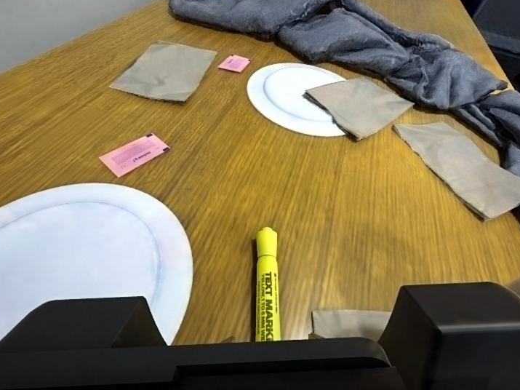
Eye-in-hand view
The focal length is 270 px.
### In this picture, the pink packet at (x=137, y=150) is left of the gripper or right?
Left

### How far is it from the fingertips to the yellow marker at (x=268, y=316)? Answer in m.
Approximately 0.043 m

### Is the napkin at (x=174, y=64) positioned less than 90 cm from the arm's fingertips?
Yes

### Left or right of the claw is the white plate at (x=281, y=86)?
Right

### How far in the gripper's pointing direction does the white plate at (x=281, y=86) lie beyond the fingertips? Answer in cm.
Approximately 30.7 cm

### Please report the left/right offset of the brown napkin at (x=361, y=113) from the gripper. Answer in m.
0.140 m right

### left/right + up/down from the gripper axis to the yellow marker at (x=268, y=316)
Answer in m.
0.001 m left, 0.021 m down

